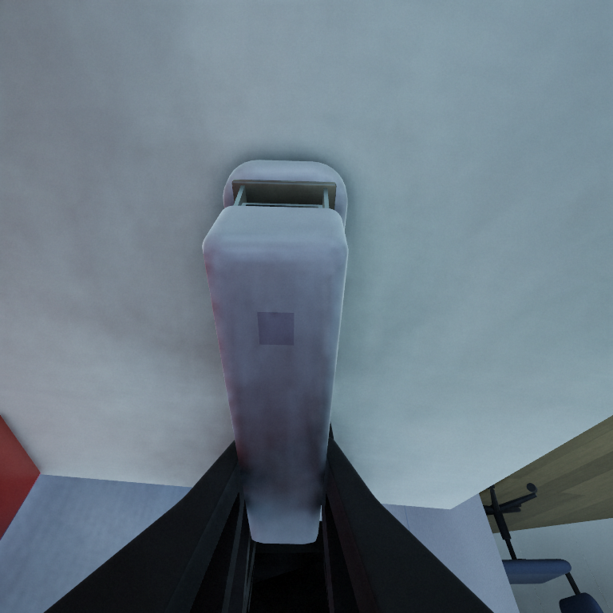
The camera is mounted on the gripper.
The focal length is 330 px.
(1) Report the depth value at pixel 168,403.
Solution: 13.9 centimetres, roughly.
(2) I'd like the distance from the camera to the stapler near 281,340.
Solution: The stapler near 281,340 sits about 5.8 centimetres away.
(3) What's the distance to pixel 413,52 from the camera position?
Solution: That's 5.9 centimetres.
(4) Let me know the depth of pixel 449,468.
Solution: 18.4 centimetres or so.
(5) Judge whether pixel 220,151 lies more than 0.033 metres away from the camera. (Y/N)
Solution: Y
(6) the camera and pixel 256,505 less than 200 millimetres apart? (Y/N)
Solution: Y
